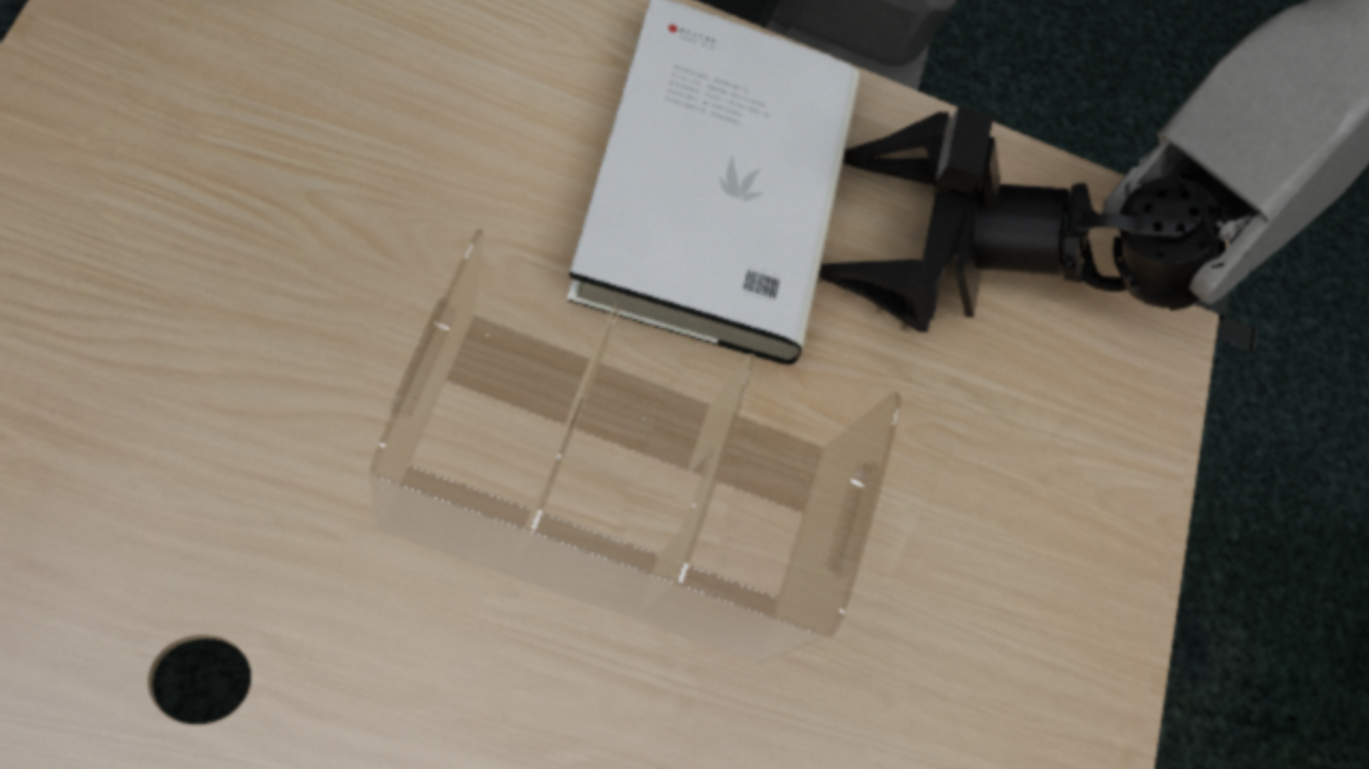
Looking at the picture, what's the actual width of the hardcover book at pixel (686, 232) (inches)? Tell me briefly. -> To fit around the hardcover book at pixel (686, 232), the fingers should spread 5.8 inches.
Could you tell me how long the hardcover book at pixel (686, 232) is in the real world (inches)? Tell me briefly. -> The length of the hardcover book at pixel (686, 232) is about 8.4 inches.
